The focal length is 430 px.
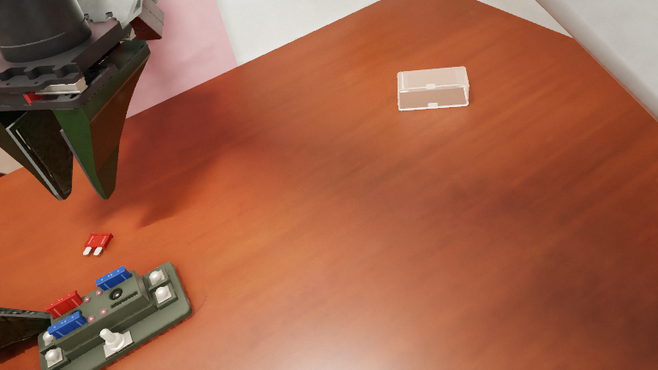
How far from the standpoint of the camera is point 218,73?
498mm

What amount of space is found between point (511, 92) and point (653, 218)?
158mm

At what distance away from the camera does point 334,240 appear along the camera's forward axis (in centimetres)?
31.8

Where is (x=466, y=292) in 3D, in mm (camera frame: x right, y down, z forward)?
(87, 68, 275)

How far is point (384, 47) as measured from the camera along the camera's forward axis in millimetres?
478

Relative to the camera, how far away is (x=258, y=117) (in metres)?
0.430

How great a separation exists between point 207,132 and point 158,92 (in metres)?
0.094

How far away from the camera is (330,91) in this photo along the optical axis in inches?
17.34

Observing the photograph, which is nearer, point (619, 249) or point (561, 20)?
point (561, 20)

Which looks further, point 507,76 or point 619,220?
point 507,76

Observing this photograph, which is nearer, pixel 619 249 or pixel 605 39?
pixel 605 39

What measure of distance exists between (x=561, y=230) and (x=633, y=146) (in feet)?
0.341

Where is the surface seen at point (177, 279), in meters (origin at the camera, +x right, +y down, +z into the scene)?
(-0.107, 0.067, 0.308)

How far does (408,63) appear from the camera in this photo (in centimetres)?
45.0

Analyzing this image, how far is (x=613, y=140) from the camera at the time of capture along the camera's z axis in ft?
1.109

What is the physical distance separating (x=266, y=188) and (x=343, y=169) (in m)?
0.067

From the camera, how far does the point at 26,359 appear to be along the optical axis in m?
0.293

